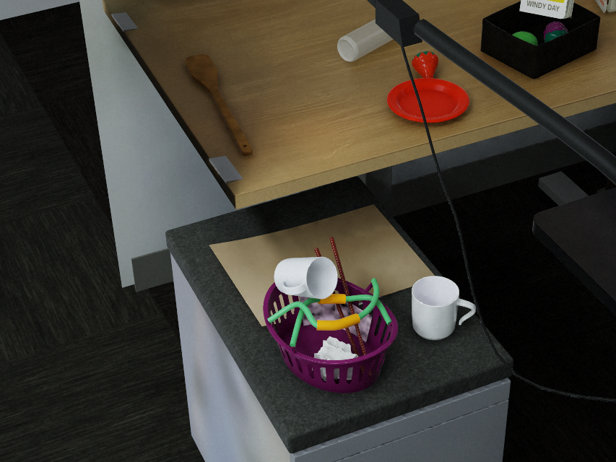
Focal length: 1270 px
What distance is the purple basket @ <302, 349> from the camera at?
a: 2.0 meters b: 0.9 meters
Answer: a: 2.0 meters
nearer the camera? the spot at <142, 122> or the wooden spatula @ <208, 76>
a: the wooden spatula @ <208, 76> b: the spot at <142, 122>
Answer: a: the wooden spatula @ <208, 76>
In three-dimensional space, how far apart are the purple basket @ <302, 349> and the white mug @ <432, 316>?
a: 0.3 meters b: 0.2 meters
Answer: b: 0.2 meters
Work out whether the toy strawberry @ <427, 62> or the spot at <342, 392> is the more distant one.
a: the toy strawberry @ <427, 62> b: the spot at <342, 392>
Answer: a: the toy strawberry @ <427, 62>
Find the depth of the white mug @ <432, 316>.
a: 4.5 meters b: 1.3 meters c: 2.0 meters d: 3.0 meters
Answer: c: 2.0 meters
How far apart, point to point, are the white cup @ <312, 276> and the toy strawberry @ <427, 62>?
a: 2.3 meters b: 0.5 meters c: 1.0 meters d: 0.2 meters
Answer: b: 0.5 meters
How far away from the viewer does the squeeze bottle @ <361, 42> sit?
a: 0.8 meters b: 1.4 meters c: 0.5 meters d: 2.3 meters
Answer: d: 2.3 meters
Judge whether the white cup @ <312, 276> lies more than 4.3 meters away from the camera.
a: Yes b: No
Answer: b: No
